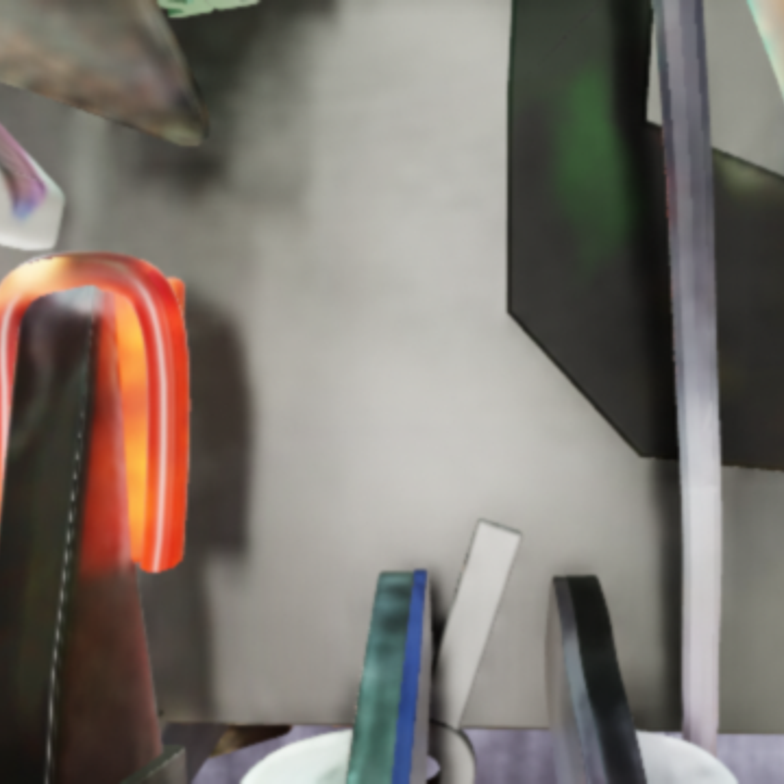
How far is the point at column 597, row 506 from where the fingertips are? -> about 26 mm
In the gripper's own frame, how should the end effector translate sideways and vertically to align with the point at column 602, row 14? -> right 17 mm; up 80 mm
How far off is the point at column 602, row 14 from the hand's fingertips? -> about 93 mm
